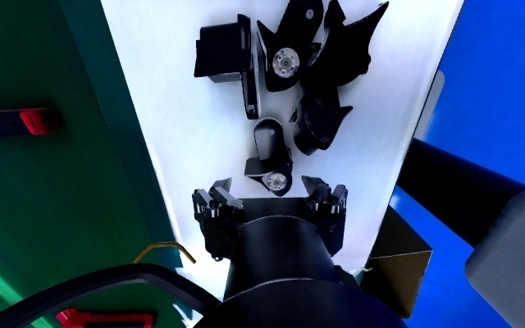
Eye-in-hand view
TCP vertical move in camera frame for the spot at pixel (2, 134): Up.
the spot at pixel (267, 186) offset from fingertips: Right by 1 mm, then down by 17 mm, then forward by 11 mm.
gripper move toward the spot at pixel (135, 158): Left by 206 mm, then up by 11 mm, then forward by 69 mm.
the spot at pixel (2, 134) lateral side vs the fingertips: Left.
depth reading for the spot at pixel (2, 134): 252 mm.
